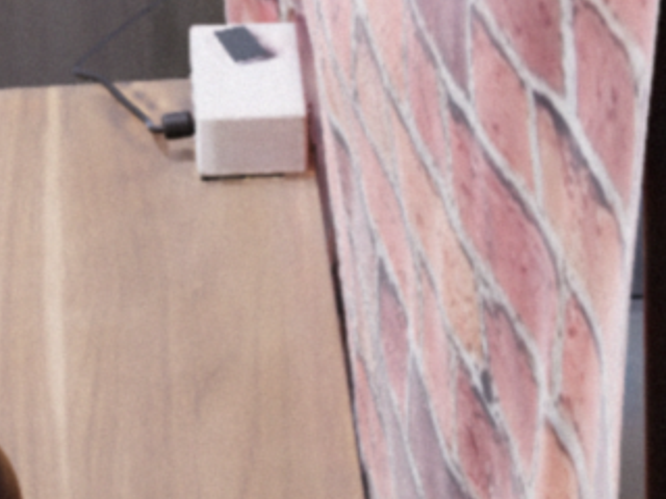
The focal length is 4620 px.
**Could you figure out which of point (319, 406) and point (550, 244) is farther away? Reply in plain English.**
I think point (319, 406).

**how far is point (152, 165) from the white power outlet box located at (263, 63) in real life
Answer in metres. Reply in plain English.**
Just about 0.1 m.

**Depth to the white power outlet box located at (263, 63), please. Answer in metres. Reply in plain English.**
It's about 3.0 m away.

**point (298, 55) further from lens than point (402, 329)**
Yes

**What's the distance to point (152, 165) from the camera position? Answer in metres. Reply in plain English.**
3.0 m.

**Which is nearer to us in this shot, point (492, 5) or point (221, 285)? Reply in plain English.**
Point (492, 5), I think.

